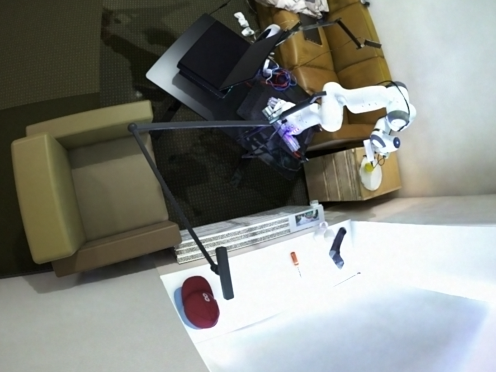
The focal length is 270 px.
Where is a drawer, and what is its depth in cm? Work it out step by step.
Pixel: (335, 177)
Edges: (329, 153), (337, 200)
Size in the image = √((337 − 329)² + (200 − 153)²) = 48 px
Actual size ≈ 38.4 cm
Distance = focal length × actual size / size in the image = 270 × 38.4 / 48 = 216.0 cm
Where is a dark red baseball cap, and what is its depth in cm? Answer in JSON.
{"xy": [205, 312], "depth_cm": 108.8}
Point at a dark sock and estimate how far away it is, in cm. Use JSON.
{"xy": [334, 250], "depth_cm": 161.9}
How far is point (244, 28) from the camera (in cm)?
238.0
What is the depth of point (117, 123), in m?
1.199
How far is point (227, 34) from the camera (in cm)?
131.1
